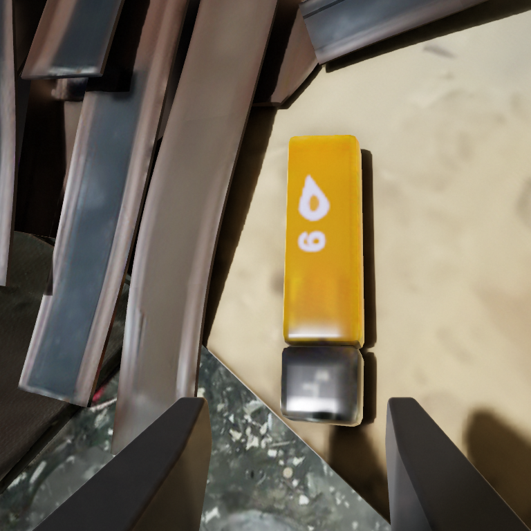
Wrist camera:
The long brown strip seen at 218,131 sideways from the fingers: how far, in metres? Round it.
Answer: 0.03 metres to the left
Would the hand remain short of the orange rectangular block following a 0.07 metres forward move along its axis? (yes/no)
Answer: No
From the wrist camera view, how far is the long dark strip seen at 63,45 from the fingertips, in metres? Round it.
Answer: Approximately 0.13 metres
